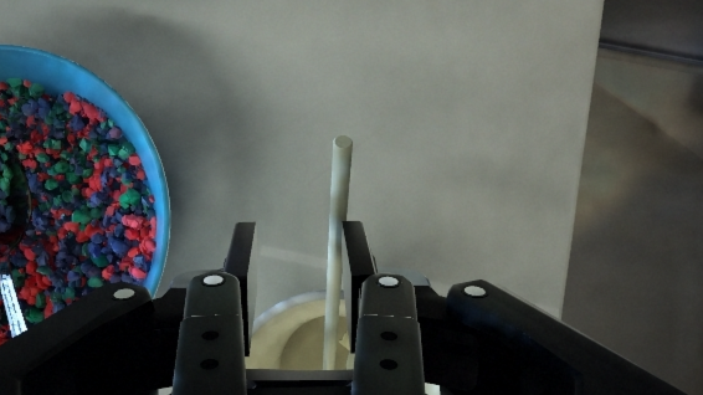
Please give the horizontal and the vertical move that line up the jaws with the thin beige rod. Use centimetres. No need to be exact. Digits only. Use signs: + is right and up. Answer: (1, -6)
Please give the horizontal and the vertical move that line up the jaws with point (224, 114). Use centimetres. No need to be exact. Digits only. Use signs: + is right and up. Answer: (-5, 0)
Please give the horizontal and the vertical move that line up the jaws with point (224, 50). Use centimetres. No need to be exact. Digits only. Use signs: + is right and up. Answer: (-5, 4)
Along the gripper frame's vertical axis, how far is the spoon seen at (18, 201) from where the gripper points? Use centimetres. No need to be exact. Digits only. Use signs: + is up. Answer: -3
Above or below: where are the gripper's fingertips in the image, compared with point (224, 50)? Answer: below
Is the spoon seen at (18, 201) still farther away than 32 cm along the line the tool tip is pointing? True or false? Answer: false
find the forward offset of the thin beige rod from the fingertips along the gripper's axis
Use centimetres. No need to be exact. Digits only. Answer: 5
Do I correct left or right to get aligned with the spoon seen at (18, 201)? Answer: left
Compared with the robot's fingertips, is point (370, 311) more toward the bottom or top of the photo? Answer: bottom
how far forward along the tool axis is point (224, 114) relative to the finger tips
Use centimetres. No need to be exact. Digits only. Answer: 19
